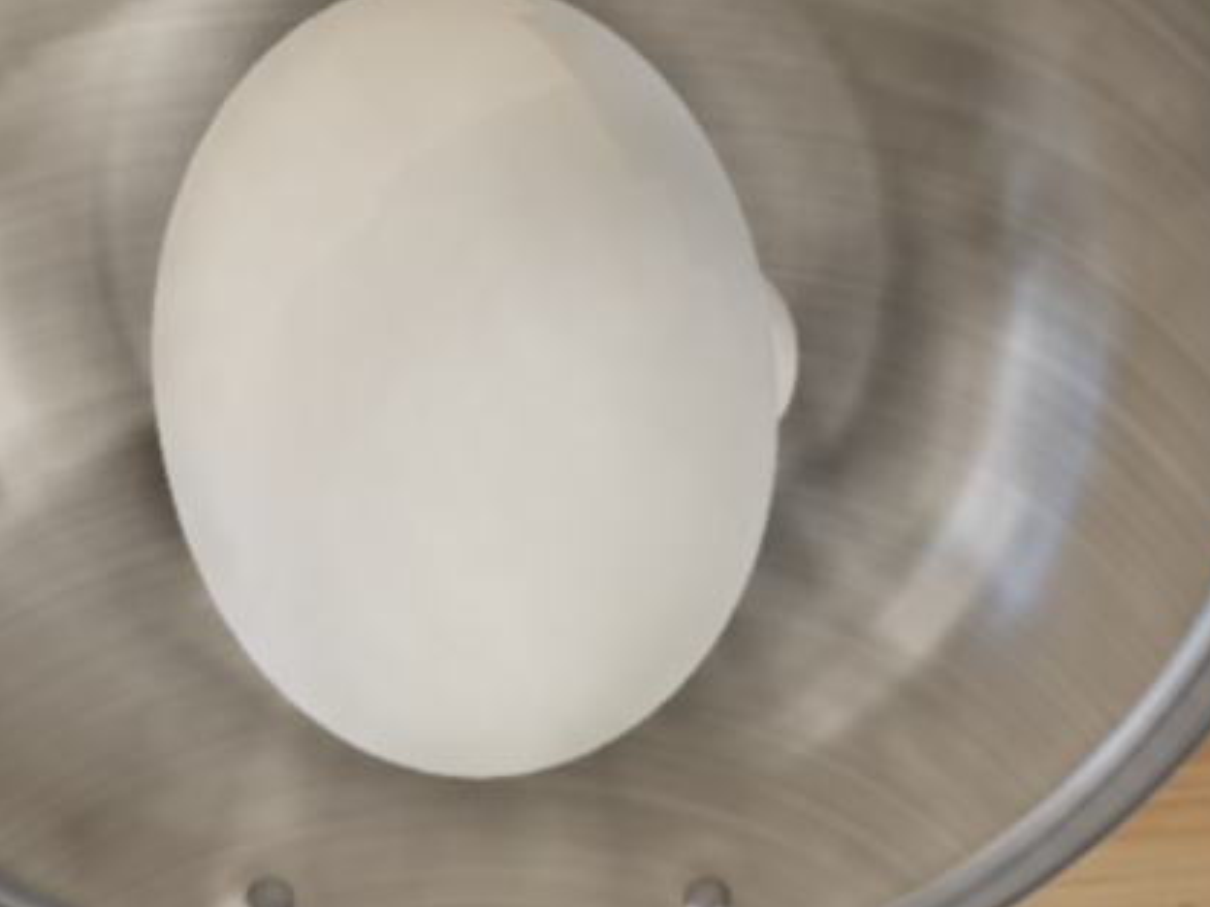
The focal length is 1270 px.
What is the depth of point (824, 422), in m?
0.100
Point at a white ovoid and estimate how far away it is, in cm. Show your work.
Position in the image: (362, 297)
Edge pixels: (304, 23), (625, 729)
Span in the image = √((625 - 304)² + (729 - 23)²) = 776 px
Real span ≈ 3.9 cm
Depth = focal length × real span / span in the image = 1270 × 3.9 / 776 = 6.4 cm
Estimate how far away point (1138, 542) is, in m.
0.083
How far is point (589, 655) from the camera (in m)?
0.060
